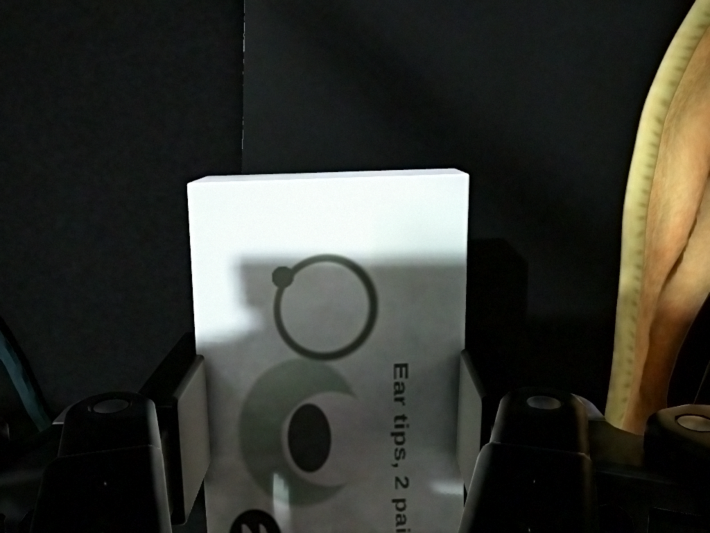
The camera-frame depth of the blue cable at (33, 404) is 212 mm.
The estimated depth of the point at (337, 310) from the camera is 123 mm.
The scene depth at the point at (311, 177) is 122 mm.
